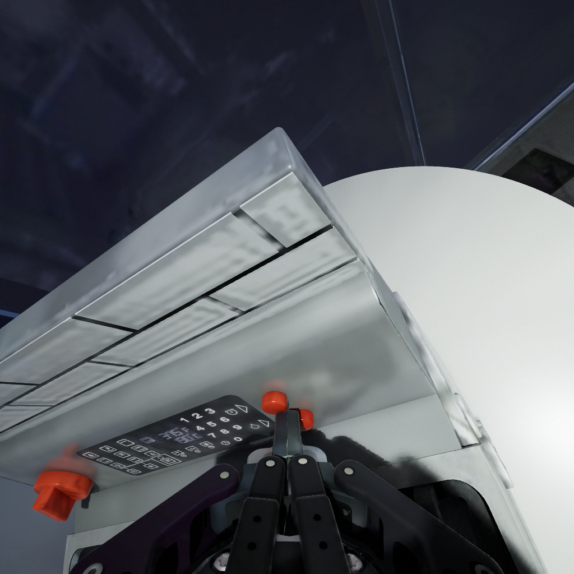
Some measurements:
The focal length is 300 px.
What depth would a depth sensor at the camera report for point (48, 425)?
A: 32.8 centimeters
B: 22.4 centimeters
B
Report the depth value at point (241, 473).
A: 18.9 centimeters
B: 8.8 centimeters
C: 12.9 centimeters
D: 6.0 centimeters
C
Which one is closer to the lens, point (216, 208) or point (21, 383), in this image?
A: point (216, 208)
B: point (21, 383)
A
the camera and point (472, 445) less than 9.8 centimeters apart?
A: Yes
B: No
B
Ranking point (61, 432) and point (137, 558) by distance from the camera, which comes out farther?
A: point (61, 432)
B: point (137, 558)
A
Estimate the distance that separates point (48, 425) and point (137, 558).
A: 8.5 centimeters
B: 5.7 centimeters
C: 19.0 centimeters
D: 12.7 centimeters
C
